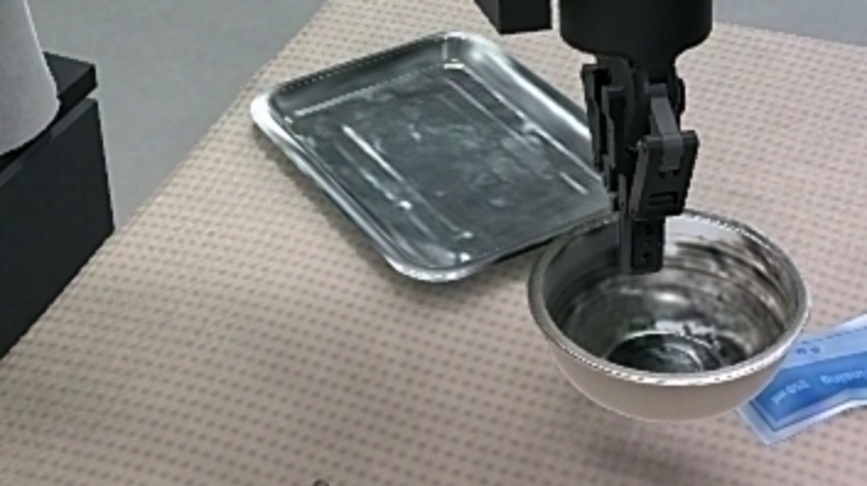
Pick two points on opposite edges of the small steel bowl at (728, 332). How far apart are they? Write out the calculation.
Actual size ≈ 13.0 cm
Opposite edges: (533, 315), (809, 315)
Size in the image = 809 − 533 = 276 px
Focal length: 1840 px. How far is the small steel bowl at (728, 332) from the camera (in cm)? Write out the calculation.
Distance from the camera = focal length × actual size ÷ size in the image = 1840 × 13.0 ÷ 276 = 86.7 cm
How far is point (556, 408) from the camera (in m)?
1.028
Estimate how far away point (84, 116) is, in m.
1.329
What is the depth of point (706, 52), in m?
1.329
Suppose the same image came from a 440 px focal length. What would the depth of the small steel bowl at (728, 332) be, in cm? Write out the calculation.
Distance from the camera = focal length × actual size ÷ size in the image = 440 × 13.0 ÷ 276 = 20.7 cm
